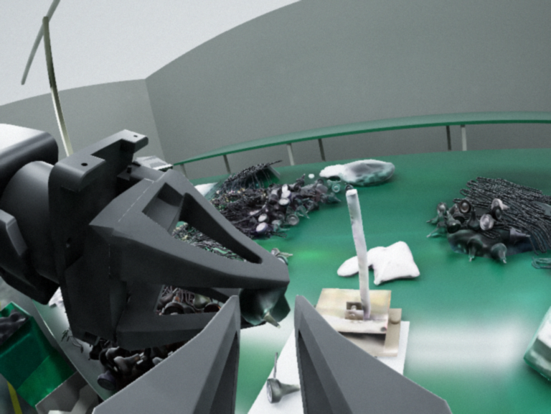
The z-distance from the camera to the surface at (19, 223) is 7.6 centimetres.
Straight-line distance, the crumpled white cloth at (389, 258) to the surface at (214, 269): 32.0 centimetres.
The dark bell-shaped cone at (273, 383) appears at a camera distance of 20.5 centimetres.
